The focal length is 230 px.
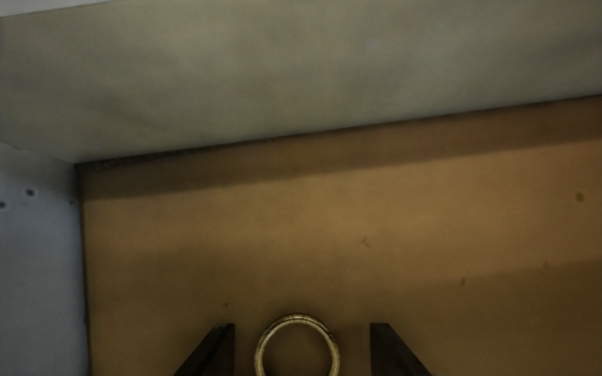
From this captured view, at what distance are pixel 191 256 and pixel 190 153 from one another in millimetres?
45

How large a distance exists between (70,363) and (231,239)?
7.7 centimetres

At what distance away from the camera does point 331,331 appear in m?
0.10

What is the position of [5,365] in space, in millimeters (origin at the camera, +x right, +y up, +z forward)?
(-93, -56, 72)

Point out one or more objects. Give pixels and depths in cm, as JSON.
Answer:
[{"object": "curved brass rod", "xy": [325, 334], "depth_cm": 9.6}]

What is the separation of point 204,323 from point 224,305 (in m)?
0.01

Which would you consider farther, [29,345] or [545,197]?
[545,197]

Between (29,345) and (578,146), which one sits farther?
(578,146)

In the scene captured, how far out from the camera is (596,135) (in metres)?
0.10

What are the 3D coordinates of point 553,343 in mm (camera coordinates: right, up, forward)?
(109, -67, 99)

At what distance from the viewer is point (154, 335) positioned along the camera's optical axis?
3.90 inches

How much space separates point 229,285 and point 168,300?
27 mm

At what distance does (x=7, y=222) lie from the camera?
7.7 centimetres

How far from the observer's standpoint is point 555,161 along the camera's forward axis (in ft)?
0.33

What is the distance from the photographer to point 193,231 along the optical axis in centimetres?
10.2

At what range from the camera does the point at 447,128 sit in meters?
0.10

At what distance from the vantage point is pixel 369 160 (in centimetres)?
10.1
